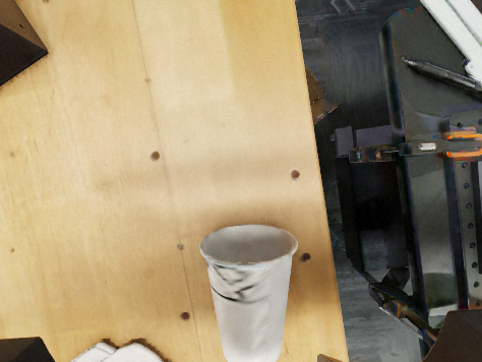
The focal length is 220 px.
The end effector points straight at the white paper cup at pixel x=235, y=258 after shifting 1.3 cm to the left and 2.1 cm up.
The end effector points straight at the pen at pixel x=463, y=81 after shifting 25.8 cm to the right and 19.9 cm up.
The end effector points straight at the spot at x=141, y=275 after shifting 10.5 cm to the left and 0.1 cm up.
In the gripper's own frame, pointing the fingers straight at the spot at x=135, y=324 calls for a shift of 11.3 cm to the left and 4.9 cm down.
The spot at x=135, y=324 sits 14.8 cm from the gripper's fingertips.
